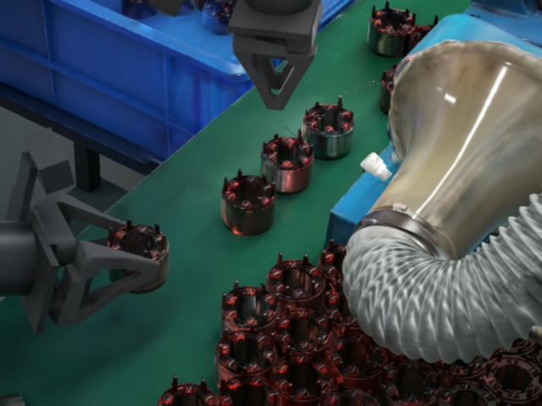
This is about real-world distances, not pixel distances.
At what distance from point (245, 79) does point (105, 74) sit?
0.206 m

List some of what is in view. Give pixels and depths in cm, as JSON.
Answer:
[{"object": "stator", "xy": [286, 159], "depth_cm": 131.4}]

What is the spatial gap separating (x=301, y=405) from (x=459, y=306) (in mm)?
187

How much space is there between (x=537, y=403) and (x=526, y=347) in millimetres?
57

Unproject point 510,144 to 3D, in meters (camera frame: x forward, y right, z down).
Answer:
(1.065, 0.182, -0.045)

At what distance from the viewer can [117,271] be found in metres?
1.092

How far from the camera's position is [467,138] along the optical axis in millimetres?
1059

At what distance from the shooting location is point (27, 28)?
1601 millimetres

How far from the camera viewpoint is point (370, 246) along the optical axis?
98.5 centimetres

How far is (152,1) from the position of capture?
1.141 metres

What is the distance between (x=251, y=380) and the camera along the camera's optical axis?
42.24 inches

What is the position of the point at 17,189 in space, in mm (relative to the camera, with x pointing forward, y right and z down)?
(1025, -186, -10)

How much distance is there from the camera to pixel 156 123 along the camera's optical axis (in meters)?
1.565

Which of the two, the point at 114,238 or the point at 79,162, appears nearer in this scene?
the point at 114,238

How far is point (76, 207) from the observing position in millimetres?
1085

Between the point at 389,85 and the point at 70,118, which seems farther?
the point at 70,118

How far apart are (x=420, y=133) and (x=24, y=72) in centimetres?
70.0

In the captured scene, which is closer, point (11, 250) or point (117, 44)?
point (11, 250)
